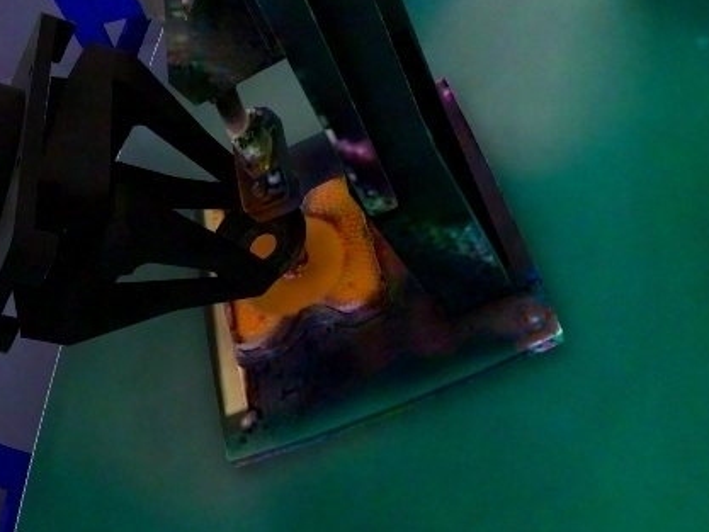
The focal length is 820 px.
distance from camera to the red-handled hand press at x=385, y=191 (meters): 0.230
pixel x=300, y=126 distance to camera (meters): 0.398
pixel x=291, y=73 z distance from camera (meters): 0.419
range to pixel x=160, y=361 (meters): 0.359
pixel x=556, y=520 depth from viewpoint (meters): 0.266
pixel x=198, y=502 or pixel x=417, y=7 nearer camera: pixel x=198, y=502
